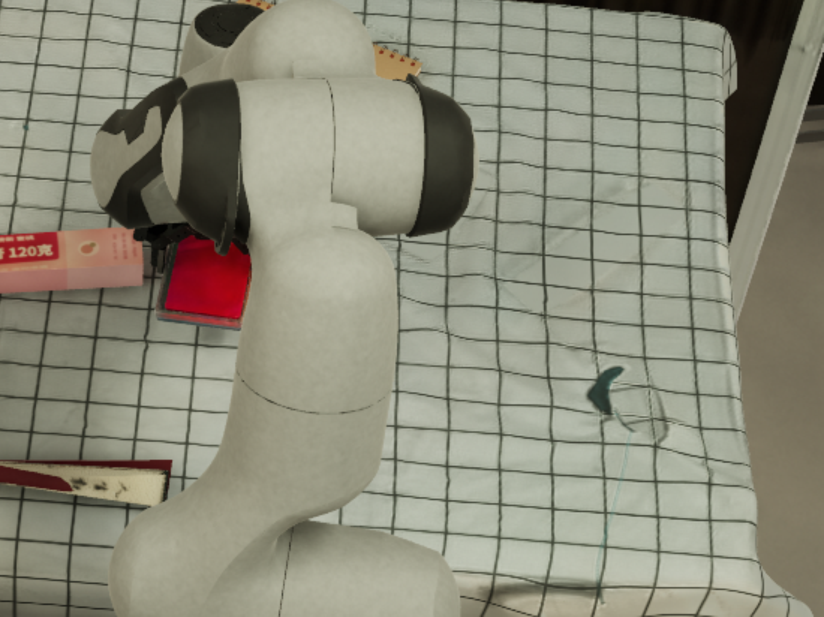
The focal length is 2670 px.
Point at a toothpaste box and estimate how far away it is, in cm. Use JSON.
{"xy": [38, 252], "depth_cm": 255.0}
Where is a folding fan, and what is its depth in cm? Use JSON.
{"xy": [95, 476], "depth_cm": 239.9}
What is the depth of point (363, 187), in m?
1.813
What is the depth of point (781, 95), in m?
3.176
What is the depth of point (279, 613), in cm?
191.8
